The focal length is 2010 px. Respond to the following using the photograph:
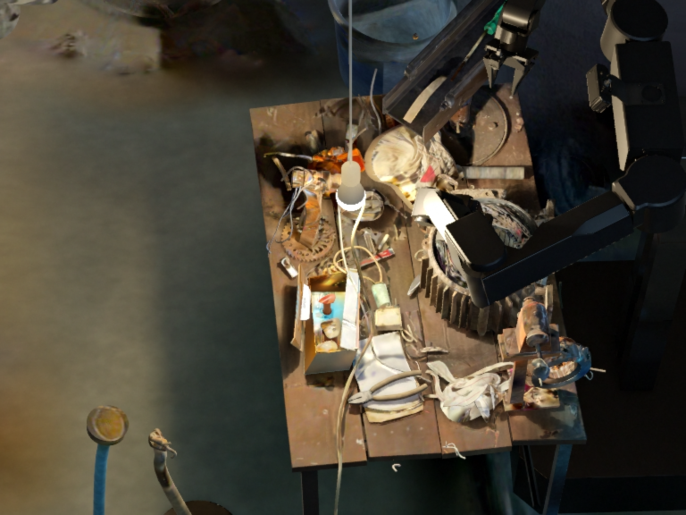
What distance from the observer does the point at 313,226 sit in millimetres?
4418

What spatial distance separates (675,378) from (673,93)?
3.831ft

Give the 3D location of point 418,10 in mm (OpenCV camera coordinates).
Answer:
(215, -702, 5700)

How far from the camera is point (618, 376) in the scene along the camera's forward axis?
16.286 ft

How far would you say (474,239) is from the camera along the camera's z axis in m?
3.884

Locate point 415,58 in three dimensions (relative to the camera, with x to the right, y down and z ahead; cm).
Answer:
(15.9, -43.4, 438.2)

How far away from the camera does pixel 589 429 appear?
489.0 cm

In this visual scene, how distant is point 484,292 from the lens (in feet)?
12.629

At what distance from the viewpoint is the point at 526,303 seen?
4.075m

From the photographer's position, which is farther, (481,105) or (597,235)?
(481,105)

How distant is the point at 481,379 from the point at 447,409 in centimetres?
9.6

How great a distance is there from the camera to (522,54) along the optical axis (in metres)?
4.270

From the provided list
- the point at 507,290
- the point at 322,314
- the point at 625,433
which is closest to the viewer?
the point at 507,290

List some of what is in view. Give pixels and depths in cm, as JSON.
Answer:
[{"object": "rusty drill stand", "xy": [314, 184], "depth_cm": 430.3}, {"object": "long whitish cylinder", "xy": [477, 170], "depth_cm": 458.9}, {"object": "small round yellow-brown cap", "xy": [114, 426], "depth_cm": 448.8}, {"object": "rusty machine", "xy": [531, 330], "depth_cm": 397.3}, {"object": "crumpled whitish strips", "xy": [462, 401], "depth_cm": 427.2}, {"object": "pale green capacitor", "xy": [380, 301], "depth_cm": 441.3}]

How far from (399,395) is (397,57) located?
1400 millimetres

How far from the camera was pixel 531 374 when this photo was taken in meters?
4.203

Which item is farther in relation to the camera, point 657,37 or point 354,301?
point 354,301

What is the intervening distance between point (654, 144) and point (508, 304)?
0.544 m
